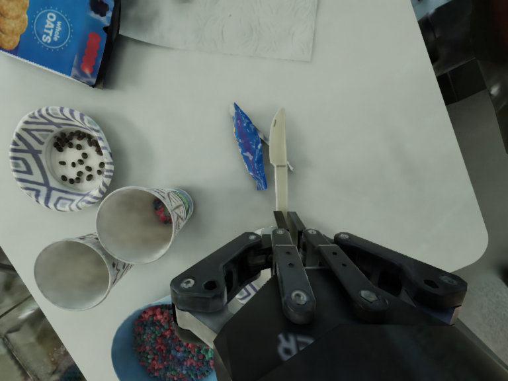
the patterned paper bowl at (27, 161) side relative to gripper (left/right): left
the paper cup at (141, 237) along-axis offset from fingertips: 8.8 cm
remaining gripper advance to the patterned paper bowl at (27, 161): 15.4 cm
the paper cup at (141, 237) L/R of the fingertips: left
